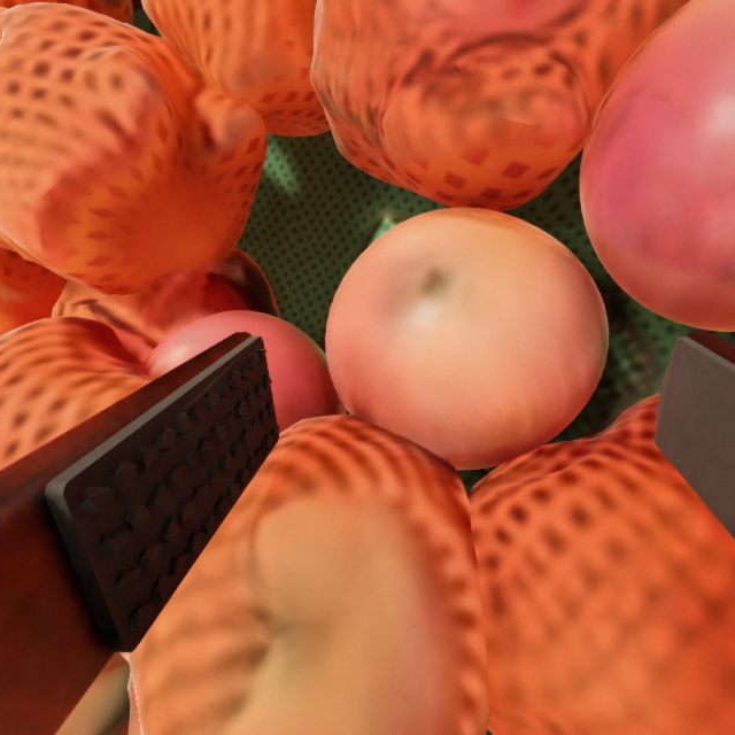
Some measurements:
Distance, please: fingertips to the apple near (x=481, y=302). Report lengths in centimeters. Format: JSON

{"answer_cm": 2.3}

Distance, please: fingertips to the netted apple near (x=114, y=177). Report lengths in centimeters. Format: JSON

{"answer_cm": 11.3}

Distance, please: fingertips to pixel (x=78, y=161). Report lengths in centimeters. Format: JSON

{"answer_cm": 11.6}

